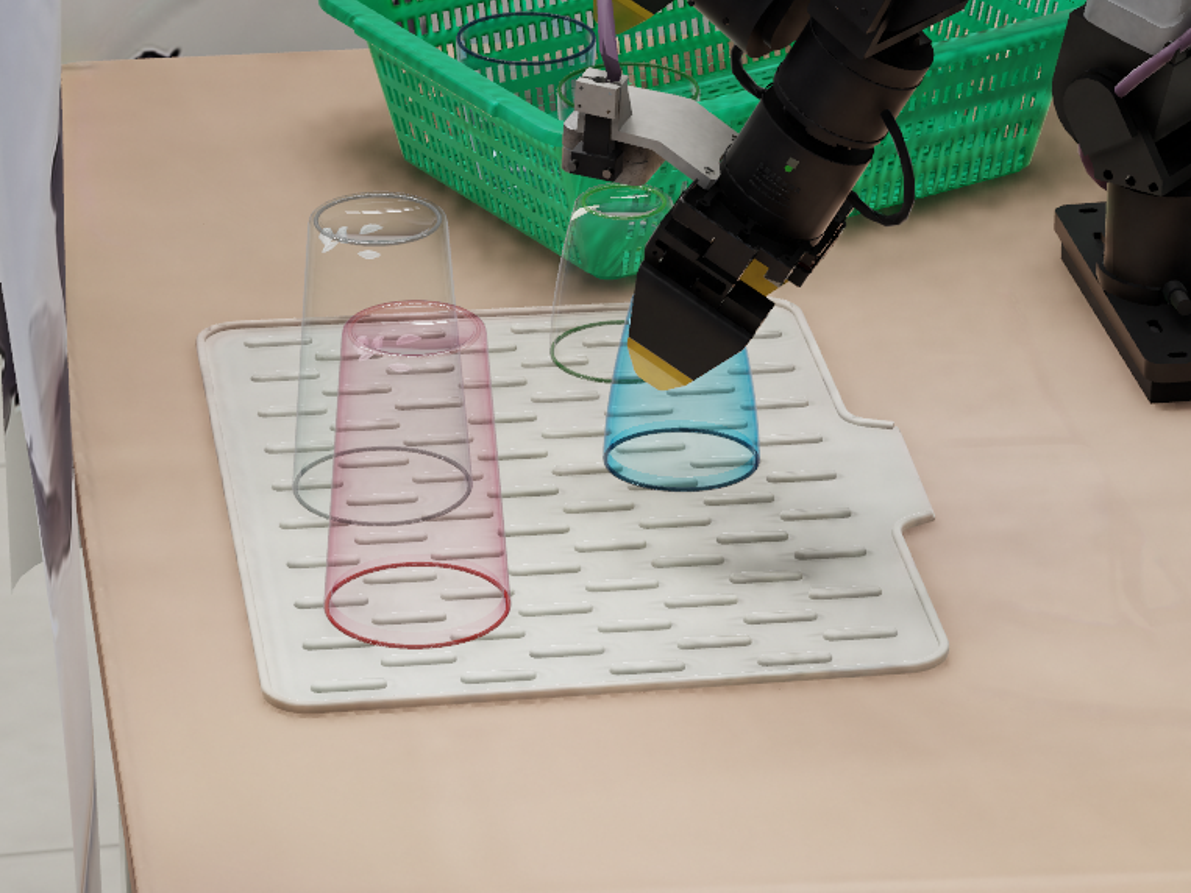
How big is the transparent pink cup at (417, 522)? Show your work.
True size: about 15.7 cm
Edges: (417, 299), (417, 649)
Size in pixels = 649 - 299 = 350 px
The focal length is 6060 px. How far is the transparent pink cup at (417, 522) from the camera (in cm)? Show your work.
Distance from the camera = focal length * true size / size in pixels = 6060 * 15.7 / 350 = 271.8 cm
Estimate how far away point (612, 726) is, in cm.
266.9
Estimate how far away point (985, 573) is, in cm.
281.1
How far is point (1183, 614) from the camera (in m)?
2.776
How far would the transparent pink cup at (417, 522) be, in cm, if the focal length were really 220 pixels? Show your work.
Distance from the camera = focal length * true size / size in pixels = 220 * 15.7 / 350 = 9.9 cm
